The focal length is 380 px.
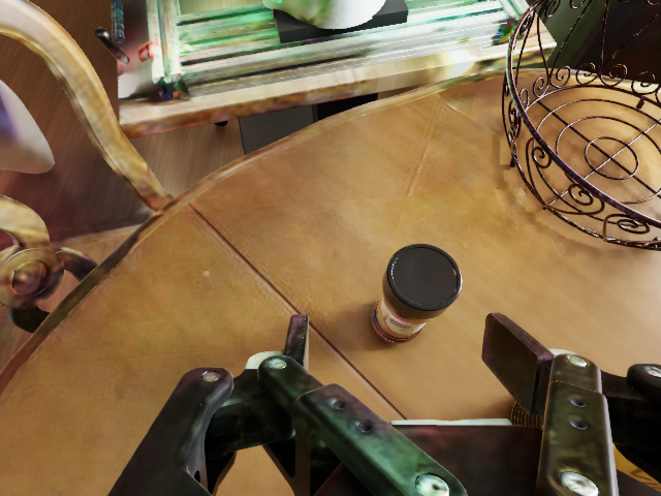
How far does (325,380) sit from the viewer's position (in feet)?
1.113

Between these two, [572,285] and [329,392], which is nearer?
[329,392]

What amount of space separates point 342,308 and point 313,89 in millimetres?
314

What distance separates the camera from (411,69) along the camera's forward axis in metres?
0.532

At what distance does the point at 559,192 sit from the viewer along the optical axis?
1.363ft

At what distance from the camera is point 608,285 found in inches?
14.65

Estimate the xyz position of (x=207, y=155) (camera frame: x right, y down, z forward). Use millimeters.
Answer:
(-443, -331, 1377)

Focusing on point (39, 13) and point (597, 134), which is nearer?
point (39, 13)

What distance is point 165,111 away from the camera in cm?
50.3

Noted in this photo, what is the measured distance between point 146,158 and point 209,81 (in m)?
1.008

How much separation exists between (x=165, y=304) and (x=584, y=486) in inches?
14.36

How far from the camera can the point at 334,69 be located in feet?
1.720

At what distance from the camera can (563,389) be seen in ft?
0.308

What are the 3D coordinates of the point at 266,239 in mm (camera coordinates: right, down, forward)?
(-65, -9, 396)

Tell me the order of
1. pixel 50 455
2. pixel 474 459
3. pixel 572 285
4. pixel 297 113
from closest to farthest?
pixel 474 459 < pixel 50 455 < pixel 572 285 < pixel 297 113

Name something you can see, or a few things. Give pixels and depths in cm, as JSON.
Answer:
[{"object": "chair", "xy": [34, 283], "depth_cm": 46.7}]

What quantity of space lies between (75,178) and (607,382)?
62.77 inches

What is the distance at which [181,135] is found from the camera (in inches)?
55.71
